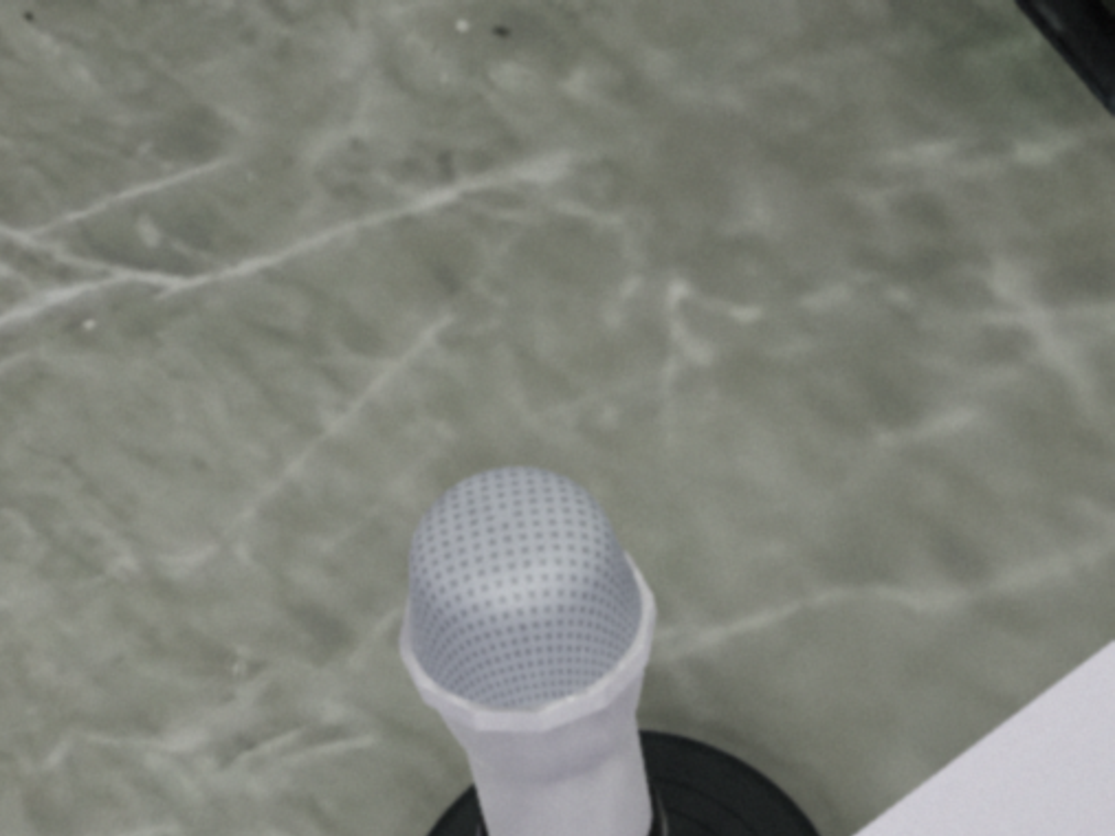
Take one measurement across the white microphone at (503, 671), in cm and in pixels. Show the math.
Physical size ≈ 4.6 cm
Opposite edges: (409, 669), (641, 676)
Size in pixels = √((641 - 409)² + (676 - 669)²) = 232 px
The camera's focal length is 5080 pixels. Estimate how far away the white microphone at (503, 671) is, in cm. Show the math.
Depth = focal length · physical size / size in pixels = 5080 · 4.6 / 232 = 100.7 cm
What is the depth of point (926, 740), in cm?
126.9
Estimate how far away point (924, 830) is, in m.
0.392
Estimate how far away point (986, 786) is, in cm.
39.4
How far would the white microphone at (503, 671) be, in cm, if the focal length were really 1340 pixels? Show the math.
Depth = focal length · physical size / size in pixels = 1340 · 4.6 / 232 = 26.6 cm
